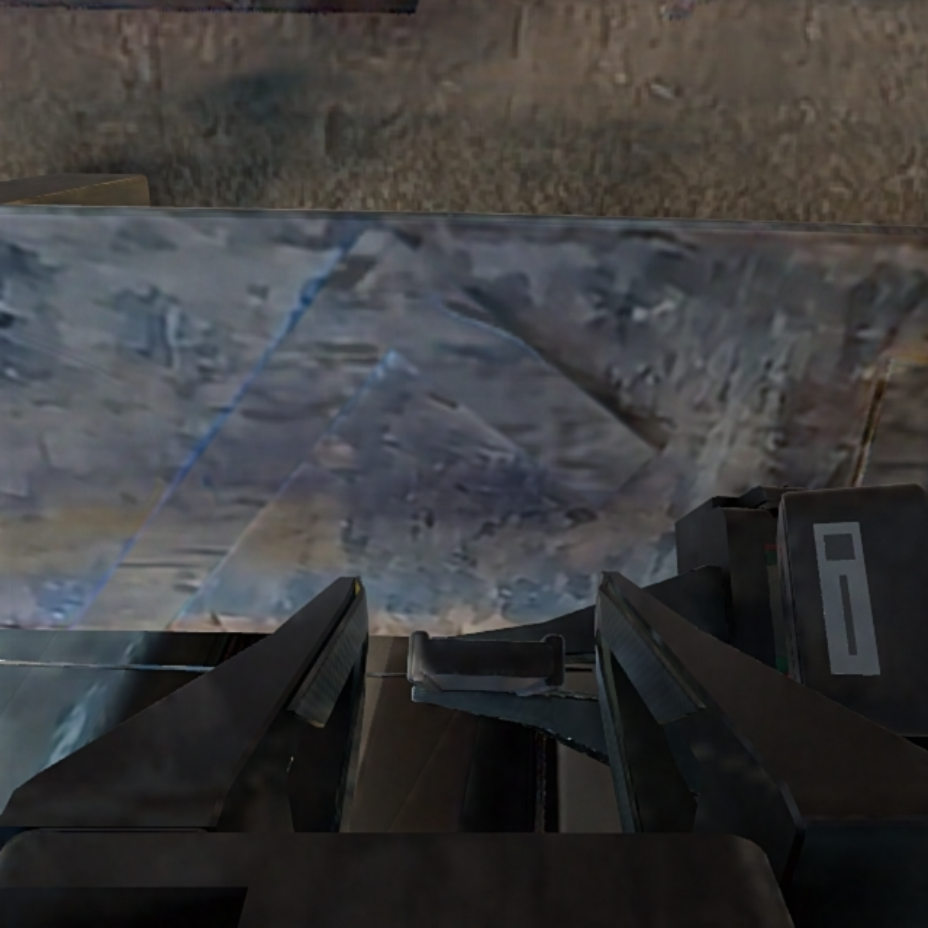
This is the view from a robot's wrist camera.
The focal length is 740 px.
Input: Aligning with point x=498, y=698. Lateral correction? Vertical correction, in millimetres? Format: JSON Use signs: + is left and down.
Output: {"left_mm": -5, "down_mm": 47}
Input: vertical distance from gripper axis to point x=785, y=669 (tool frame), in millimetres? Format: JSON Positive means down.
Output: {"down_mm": 32}
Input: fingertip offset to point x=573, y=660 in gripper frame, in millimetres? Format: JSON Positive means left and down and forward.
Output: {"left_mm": -24, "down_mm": 38, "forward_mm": 27}
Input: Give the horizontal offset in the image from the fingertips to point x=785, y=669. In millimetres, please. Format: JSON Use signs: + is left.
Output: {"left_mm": -73}
